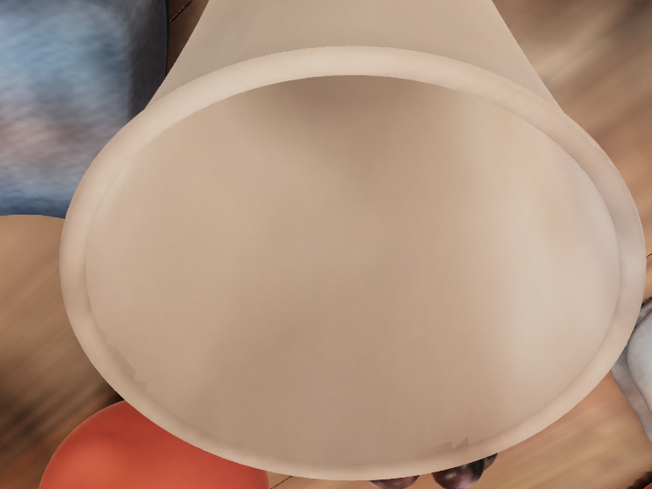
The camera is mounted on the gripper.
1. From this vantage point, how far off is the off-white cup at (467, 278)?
19.5 centimetres
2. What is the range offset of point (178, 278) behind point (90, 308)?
2.7 centimetres
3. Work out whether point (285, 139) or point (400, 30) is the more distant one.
point (285, 139)
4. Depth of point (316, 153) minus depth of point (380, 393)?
3.1 centimetres
